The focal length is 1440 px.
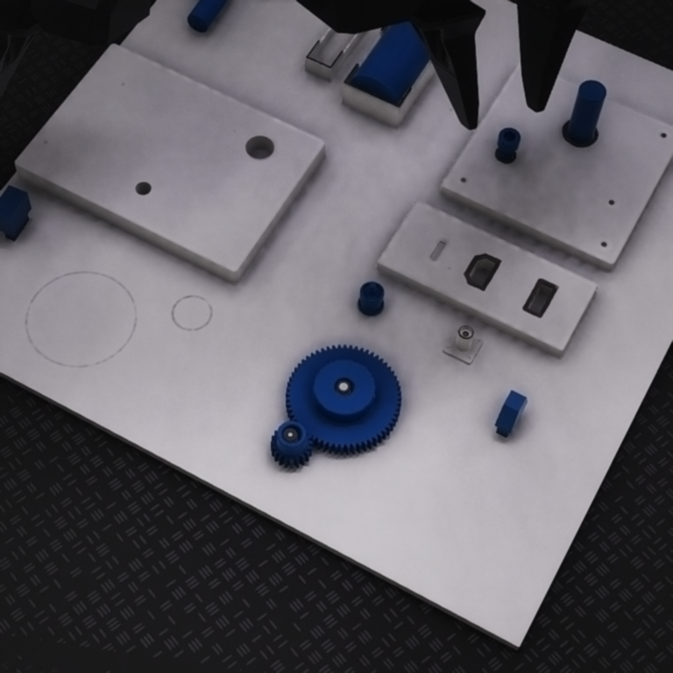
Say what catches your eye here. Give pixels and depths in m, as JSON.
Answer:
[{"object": "thin blue cylinder", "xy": [204, 18], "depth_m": 0.897}, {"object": "blue peg", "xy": [594, 95], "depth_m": 0.831}, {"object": "small blue cylinder", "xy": [509, 144], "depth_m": 0.839}, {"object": "blue plug block", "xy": [12, 214], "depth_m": 0.806}]

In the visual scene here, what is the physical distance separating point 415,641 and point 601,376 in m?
0.183

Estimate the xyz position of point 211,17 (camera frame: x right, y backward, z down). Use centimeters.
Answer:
(-7.8, -90.1, -20.0)

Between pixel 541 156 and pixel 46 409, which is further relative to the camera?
pixel 541 156

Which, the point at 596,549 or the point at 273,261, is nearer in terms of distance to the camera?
the point at 596,549

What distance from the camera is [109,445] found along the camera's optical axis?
0.774m

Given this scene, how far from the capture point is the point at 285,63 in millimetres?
898

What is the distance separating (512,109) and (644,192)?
0.313ft

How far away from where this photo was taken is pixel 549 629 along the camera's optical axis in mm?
732

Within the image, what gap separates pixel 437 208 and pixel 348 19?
253 millimetres

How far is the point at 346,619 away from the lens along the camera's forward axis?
731 mm

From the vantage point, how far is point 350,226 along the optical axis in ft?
2.757

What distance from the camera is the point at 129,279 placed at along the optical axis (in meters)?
0.818

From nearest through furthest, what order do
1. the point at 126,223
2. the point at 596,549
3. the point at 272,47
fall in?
the point at 596,549 < the point at 126,223 < the point at 272,47

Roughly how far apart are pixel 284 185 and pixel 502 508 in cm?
22.8

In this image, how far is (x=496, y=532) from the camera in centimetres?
75.0

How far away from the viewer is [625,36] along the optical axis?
0.926 metres

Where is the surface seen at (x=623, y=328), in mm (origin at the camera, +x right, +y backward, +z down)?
(162, -812, -5)
